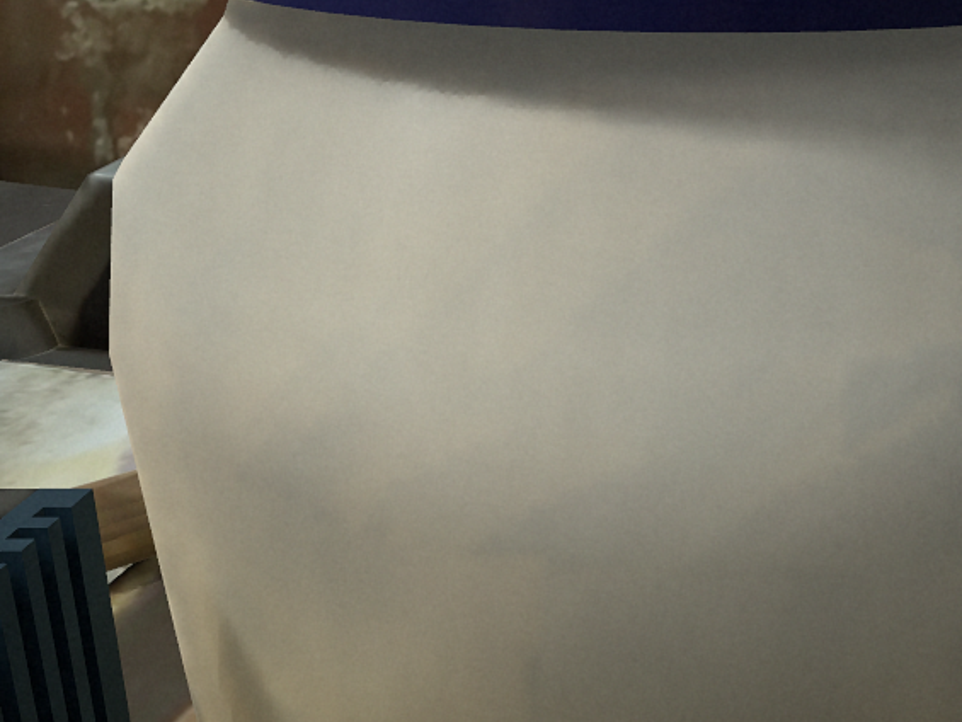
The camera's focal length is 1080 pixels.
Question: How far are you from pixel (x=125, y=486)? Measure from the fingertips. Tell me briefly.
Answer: 9.2 inches in a straight line.

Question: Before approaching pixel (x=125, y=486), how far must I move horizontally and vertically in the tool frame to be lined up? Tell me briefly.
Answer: Move the gripper 4.7 inches left and 2.2 inches down.

